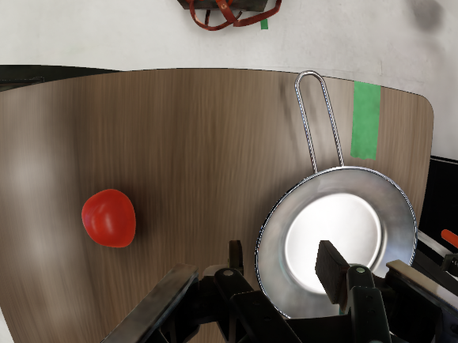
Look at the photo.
Should the TCP slide left or right to align with the red round fruit at (x=112, y=216)?
=> left
Should the TCP slide left or right to align with the spot at pixel (x=179, y=179)?
=> left
Should the TCP slide left or right to align with the spot at pixel (x=403, y=133)?
=> right
Should the TCP slide left or right to align with the spot at pixel (x=427, y=122)?
=> right
In the gripper frame, how far must I translate up or down so I'm aligned with the red round fruit at (x=112, y=216) (cm)?
=> up by 1.3 centimetres
The red round fruit at (x=112, y=216): still ahead of the fingertips after they advance 1 centimetre in the direction they face? Write 1 for yes and 0 for no.
=> 1
